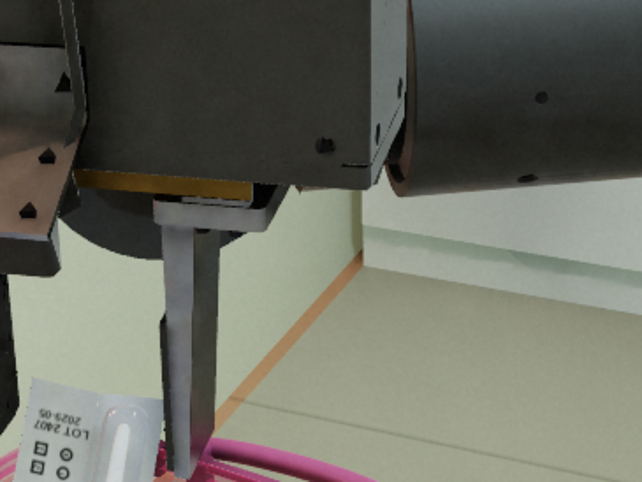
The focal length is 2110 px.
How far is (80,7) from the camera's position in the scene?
46.9 cm

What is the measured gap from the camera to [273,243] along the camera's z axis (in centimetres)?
249.3

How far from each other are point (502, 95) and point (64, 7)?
0.22 m

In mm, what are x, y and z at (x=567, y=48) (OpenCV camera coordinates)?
(73, -57, 644)

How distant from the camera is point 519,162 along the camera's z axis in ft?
2.18

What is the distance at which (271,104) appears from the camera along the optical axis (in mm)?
470

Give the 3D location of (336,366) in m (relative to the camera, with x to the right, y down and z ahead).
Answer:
(0.019, 0.148, 2.503)

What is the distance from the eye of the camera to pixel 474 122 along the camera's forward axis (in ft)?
2.13

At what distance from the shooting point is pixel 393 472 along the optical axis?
2298 mm

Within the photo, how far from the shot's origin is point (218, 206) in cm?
48.7

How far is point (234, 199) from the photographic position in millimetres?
487

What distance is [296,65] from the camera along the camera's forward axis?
0.46 metres

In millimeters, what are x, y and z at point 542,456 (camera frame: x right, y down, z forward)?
(240, 235, 2324)
